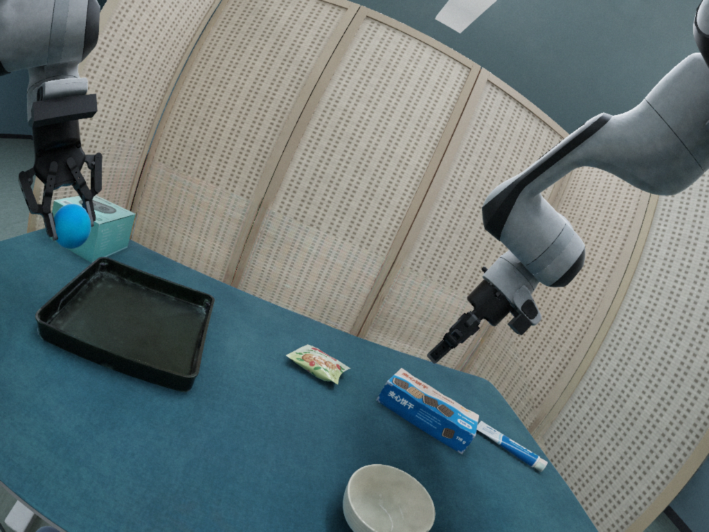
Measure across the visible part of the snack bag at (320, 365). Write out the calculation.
True span ≈ 10.4 cm
Edges: (295, 350), (339, 376)
Span in pixels = √((339 − 295)² + (376 − 350)²) = 51 px
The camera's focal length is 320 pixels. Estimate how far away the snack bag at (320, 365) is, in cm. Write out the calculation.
Distance = focal length × true span ÷ span in pixels = 320 × 10.4 ÷ 51 = 65.3 cm
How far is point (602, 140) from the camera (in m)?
0.258
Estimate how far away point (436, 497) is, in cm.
39.3
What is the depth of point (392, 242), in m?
1.075
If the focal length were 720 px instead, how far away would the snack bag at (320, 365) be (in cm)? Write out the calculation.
Distance = focal length × true span ÷ span in pixels = 720 × 10.4 ÷ 51 = 146.8 cm
